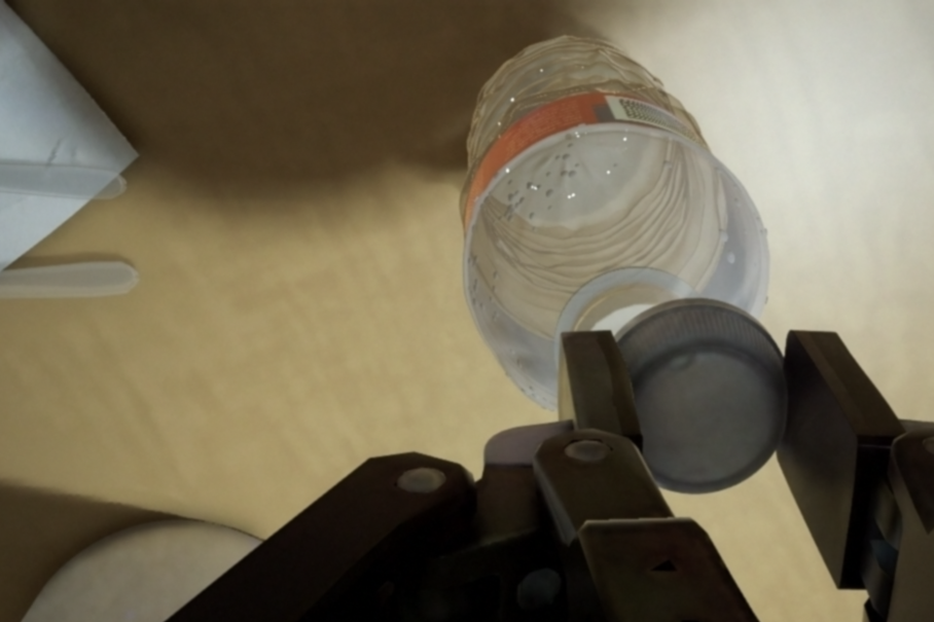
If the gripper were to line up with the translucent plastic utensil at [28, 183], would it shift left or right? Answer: left
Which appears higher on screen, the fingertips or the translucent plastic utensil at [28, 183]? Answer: the translucent plastic utensil at [28, 183]
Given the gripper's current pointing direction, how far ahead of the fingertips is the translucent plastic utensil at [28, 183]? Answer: 9 inches
